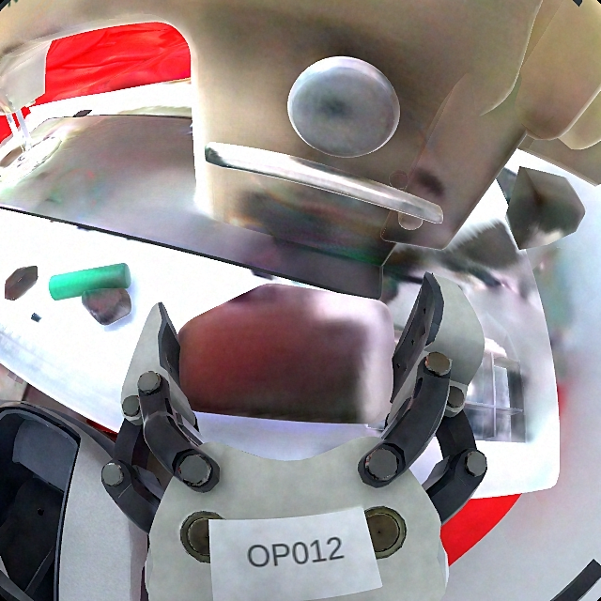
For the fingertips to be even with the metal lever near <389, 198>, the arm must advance 0.8 inches.
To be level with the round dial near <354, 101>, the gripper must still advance 0.7 inches.
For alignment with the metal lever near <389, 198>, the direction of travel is right.
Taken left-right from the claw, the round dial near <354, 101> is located 1.0 inches right.
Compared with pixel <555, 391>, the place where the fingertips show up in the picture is higher.
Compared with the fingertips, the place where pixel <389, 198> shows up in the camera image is higher.
